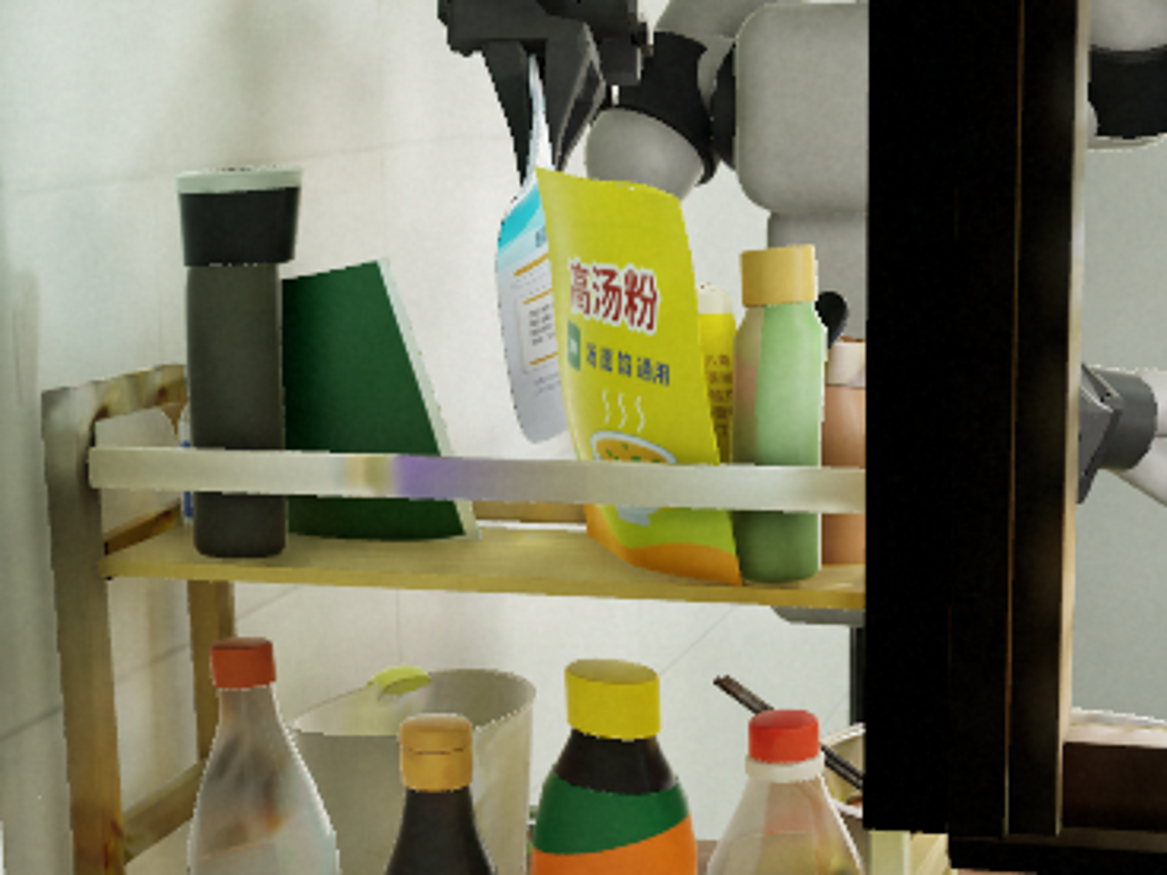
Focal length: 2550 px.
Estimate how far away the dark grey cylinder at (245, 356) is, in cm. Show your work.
Physical span ≈ 4.4 cm
Opposite edges: (187, 359), (281, 355)
Span in the image = √((281 - 187)² + (359 - 355)²) = 94 px
Distance = focal length · physical span / span in the image = 2550 · 4.4 / 94 = 119.4 cm
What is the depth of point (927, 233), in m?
0.98
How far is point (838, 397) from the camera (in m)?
1.16
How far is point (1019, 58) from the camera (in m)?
0.95
